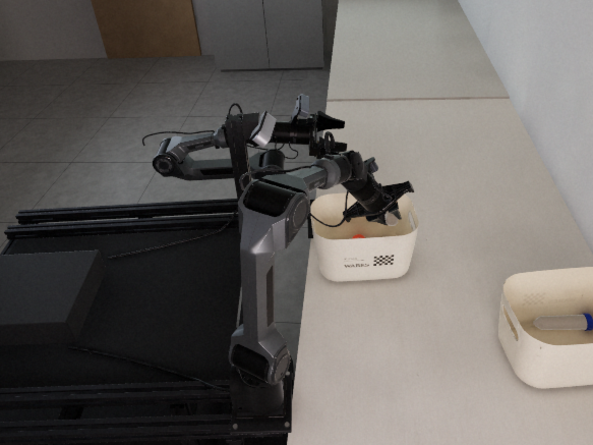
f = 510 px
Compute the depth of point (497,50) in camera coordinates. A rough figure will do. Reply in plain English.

Roughly 2.1 m from the viewpoint.

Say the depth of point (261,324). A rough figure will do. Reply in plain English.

I'd say 0.8 m.

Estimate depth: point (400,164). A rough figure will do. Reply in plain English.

Close to 1.6 m.

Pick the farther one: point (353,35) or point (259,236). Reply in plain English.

Point (353,35).

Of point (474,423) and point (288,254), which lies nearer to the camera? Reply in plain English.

The nearer one is point (474,423).

